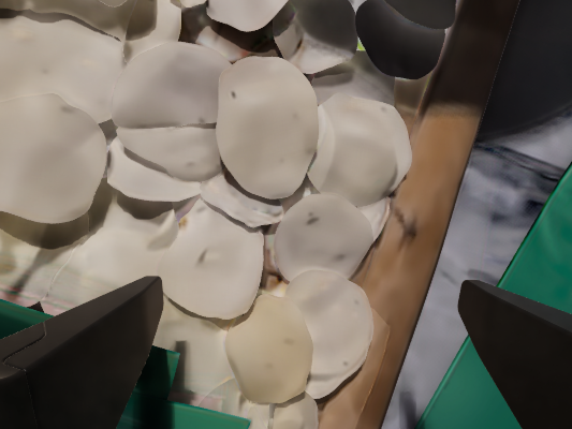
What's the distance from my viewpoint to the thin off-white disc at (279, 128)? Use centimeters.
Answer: 15
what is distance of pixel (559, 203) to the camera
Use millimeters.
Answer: 187
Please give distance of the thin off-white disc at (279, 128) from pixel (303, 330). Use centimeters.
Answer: 8
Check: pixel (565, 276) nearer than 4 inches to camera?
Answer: no
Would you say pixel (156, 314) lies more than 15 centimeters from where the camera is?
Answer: no
